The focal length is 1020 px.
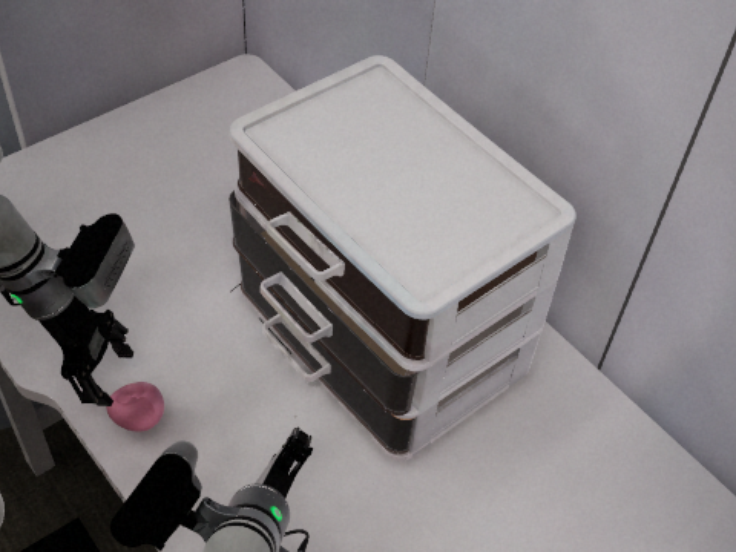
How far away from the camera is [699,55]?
96.8 cm

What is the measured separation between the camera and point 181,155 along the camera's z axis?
5.042 feet

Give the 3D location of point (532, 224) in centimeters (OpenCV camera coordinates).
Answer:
(17.6, -5.5, 109.1)

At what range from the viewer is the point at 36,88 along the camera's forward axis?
1483 mm

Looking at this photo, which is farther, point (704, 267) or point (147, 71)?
point (147, 71)

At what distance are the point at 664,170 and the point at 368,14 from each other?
0.510m

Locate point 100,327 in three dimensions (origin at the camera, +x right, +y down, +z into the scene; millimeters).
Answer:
(-299, 57, 1149)

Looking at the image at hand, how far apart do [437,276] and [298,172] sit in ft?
0.670

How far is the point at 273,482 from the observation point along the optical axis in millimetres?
938

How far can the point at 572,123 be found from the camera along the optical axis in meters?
1.164

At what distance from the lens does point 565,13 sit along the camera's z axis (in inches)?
43.03

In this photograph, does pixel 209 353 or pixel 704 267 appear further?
pixel 209 353

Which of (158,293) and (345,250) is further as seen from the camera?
(158,293)

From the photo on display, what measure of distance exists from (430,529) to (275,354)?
12.01 inches

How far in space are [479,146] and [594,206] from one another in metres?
0.159

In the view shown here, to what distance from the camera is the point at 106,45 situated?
151.6 cm

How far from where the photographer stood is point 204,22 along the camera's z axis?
1614 millimetres
